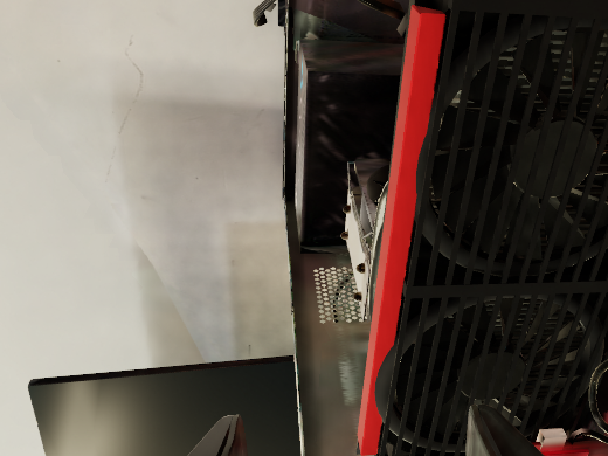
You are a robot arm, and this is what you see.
gripper to the spot at column 539, row 73: go left or go right?
=> Right.
Lateral offset, tool tip to the spot at column 304, row 343?
=> Left: 2.8 cm.
What planar nudge makes the fingers point straight at the spot at column 451, row 135?
=> Right: 3.7 cm, then up: 2.0 cm.
